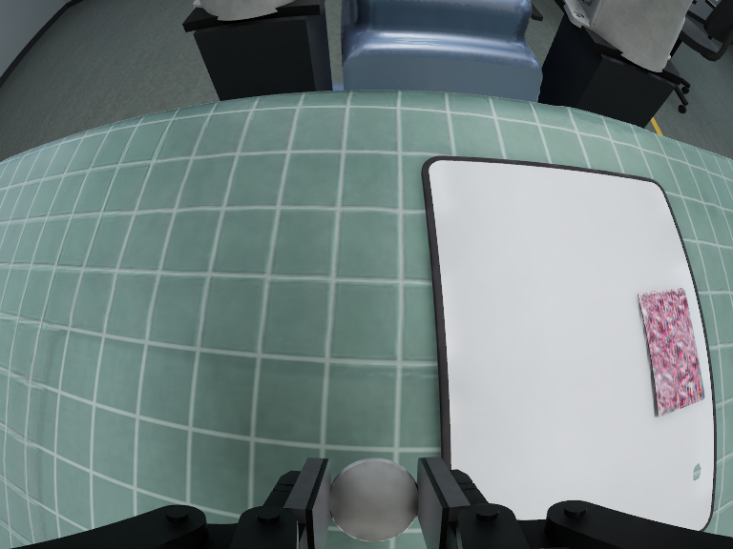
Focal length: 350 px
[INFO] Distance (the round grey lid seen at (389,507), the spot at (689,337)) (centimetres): 24.5
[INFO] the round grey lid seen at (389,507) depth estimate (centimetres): 9.3
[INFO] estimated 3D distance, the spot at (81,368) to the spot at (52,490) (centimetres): 10.0
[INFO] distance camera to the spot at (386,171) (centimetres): 22.7
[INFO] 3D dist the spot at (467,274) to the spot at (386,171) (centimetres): 8.8
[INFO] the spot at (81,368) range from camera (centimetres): 17.8
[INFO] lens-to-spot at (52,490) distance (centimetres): 14.2
